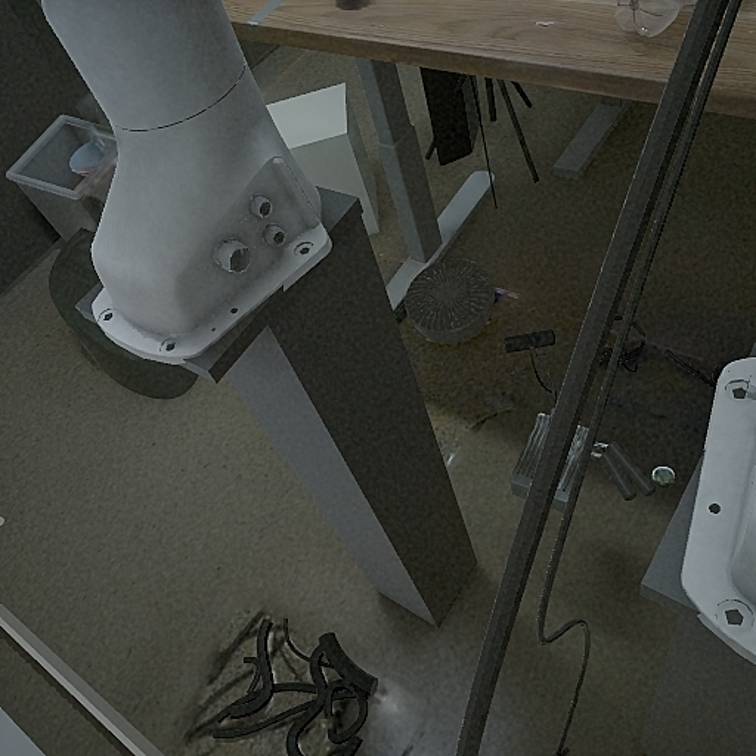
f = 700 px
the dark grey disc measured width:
0.21 m.
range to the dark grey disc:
1.59 m.
